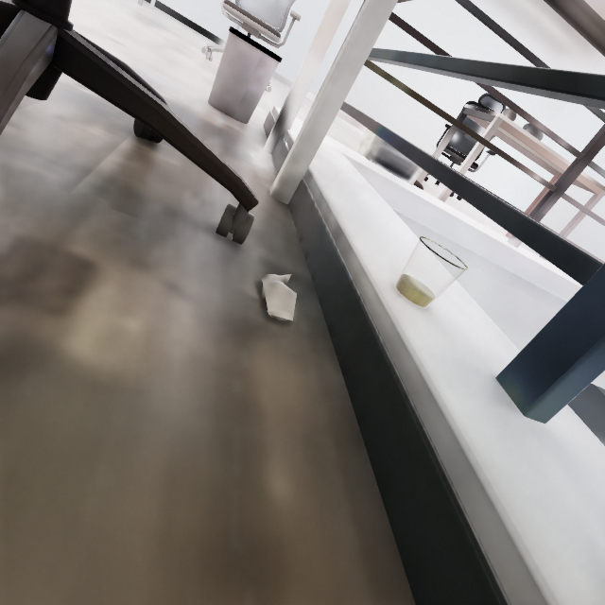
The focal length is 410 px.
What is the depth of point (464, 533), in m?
0.297
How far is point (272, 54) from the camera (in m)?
1.540
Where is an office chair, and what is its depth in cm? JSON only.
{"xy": [43, 30], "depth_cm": 47.6}
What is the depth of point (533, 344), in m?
0.457
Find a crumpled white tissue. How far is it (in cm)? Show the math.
Location: (276, 293)
Opposite edges: (262, 297), (296, 297)
Apparent span = 296 − 262 = 34 px
Physical span ≈ 4.9 cm
Distance from the camera = focal length × physical span ÷ apparent span = 410 × 4.9 ÷ 34 = 59.1 cm
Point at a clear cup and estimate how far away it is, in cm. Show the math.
Location: (436, 274)
Opposite edges: (407, 261), (447, 288)
Apparent span = √((447 − 407)² + (288 − 261)²) = 48 px
Physical span ≈ 6.3 cm
Distance from the camera = focal length × physical span ÷ apparent span = 410 × 6.3 ÷ 48 = 53.8 cm
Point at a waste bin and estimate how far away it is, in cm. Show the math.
Location: (260, 64)
Opposite edges: (219, 65), (264, 89)
Apparent span = √((264 − 219)² + (89 − 65)²) = 51 px
Physical span ≈ 18.9 cm
Distance from the camera = focal length × physical span ÷ apparent span = 410 × 18.9 ÷ 51 = 151.9 cm
